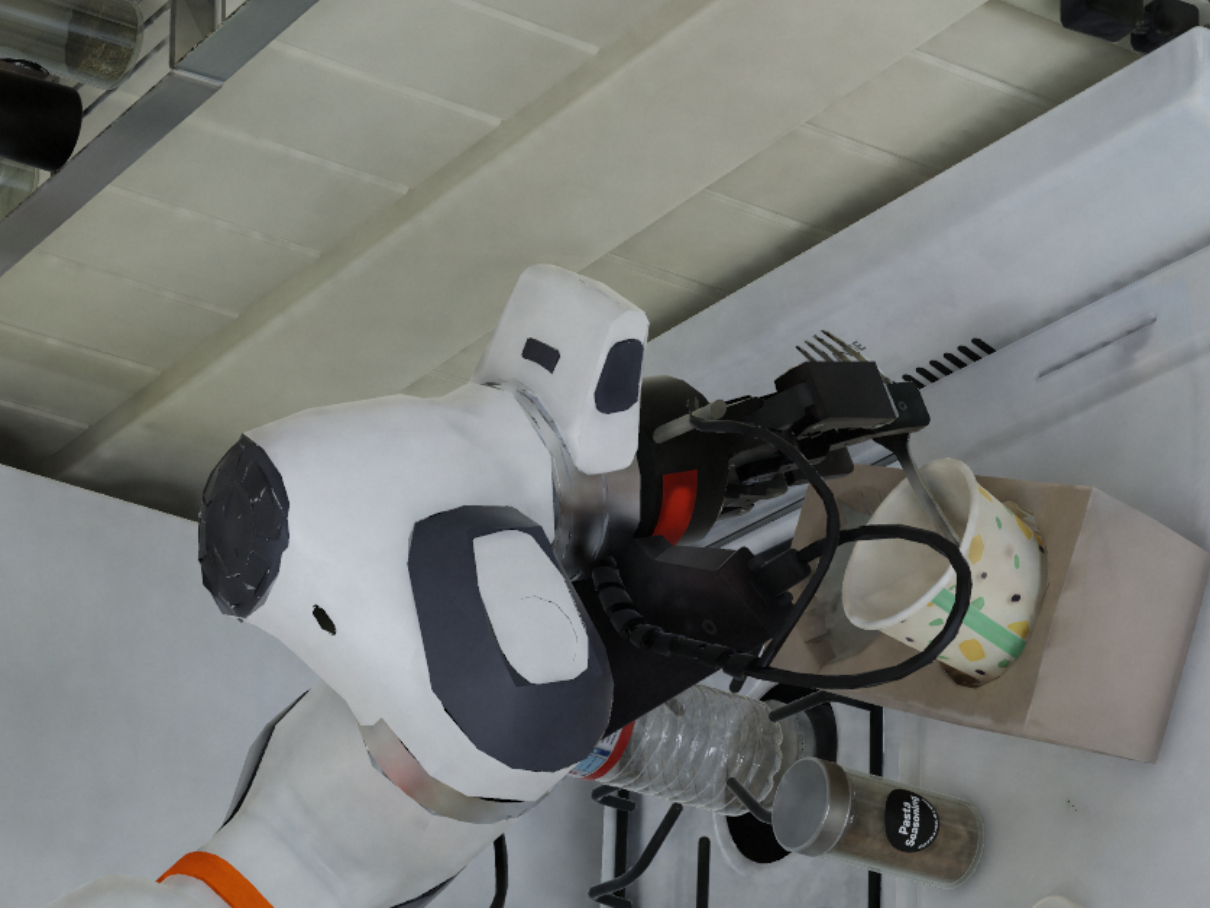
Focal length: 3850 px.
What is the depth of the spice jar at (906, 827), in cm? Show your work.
True span ~ 4.3 cm
Edge pixels: (894, 876), (917, 786)
Span in pixels = sqrt((917 - 894)**2 + (876 - 786)**2) = 93 px
Depth = focal length * true span / span in pixels = 3850 * 4.3 / 93 = 178.0 cm
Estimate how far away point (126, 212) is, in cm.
194.3
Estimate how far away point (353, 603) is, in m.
1.48
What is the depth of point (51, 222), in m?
1.77
